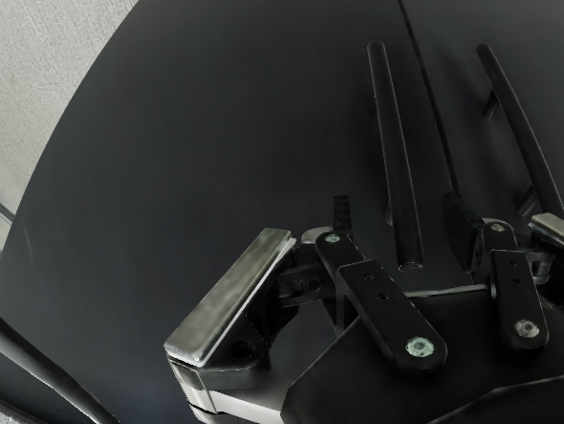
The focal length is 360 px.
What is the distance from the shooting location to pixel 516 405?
3.3cm

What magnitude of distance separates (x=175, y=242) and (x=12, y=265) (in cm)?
13.4

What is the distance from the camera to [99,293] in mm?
189

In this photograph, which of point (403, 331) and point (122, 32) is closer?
point (403, 331)

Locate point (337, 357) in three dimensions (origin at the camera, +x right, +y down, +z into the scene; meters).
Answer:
(0.012, 0.033, 0.077)

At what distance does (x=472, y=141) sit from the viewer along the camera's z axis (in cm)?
20.3

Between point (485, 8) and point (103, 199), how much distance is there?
1.264 ft

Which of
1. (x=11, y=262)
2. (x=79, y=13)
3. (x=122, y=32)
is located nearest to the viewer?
(x=11, y=262)

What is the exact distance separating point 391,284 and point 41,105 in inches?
56.91

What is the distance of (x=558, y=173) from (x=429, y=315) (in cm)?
17.6

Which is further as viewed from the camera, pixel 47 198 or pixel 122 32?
pixel 122 32

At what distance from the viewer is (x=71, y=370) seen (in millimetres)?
167

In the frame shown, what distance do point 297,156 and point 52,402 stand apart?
0.697 ft

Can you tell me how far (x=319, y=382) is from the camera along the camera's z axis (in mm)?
71

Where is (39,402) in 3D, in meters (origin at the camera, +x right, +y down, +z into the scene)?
(-0.144, 0.115, 0.159)

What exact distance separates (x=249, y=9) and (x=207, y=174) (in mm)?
201

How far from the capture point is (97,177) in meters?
0.231

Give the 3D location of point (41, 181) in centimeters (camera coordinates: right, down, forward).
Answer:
(-19.0, -1.6, 23.8)

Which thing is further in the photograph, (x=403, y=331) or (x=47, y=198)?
(x=47, y=198)

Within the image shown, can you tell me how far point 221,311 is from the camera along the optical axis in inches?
3.35

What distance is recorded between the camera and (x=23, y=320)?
0.606 ft

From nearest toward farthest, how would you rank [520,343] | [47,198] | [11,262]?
[520,343] → [11,262] → [47,198]

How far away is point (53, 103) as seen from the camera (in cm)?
109.8
